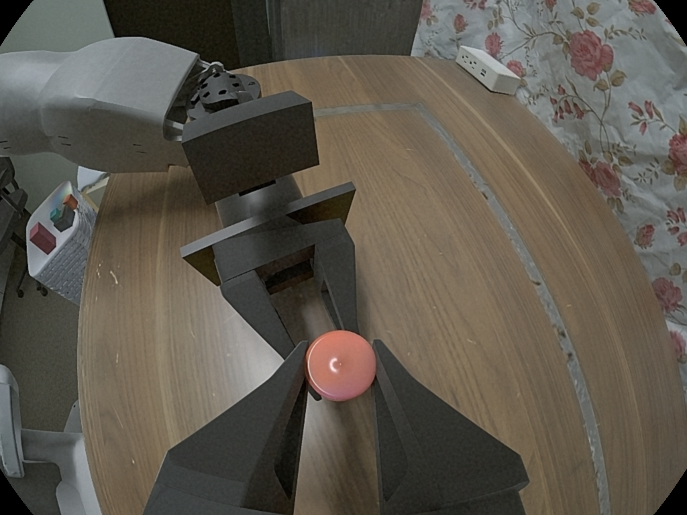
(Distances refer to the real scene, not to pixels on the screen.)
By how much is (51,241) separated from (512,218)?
1.07 metres

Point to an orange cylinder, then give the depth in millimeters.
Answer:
(335, 364), 95 millimeters

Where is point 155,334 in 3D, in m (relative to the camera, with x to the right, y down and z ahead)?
(-0.159, 0.065, 0.191)

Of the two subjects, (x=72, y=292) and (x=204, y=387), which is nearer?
(x=204, y=387)

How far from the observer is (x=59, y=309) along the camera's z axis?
3.191 ft

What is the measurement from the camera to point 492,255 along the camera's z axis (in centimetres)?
24.4

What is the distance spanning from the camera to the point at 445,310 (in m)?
0.22

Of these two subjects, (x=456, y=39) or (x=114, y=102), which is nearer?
(x=114, y=102)

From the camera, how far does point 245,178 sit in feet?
0.28

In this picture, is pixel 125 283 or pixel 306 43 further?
pixel 306 43

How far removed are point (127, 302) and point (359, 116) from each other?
0.35 meters

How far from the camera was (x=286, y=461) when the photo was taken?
3.06 inches

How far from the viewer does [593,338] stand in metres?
0.20

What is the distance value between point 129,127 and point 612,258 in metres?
0.54

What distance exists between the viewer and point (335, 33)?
4.411 feet

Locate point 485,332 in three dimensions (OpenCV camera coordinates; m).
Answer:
(0.120, 0.063, 0.208)

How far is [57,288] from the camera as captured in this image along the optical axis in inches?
21.90

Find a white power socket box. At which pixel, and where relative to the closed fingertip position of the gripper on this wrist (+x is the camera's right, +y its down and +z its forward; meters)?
[491, 73], offset (0.287, -0.394, 0.289)

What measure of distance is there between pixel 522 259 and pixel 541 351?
0.312 ft
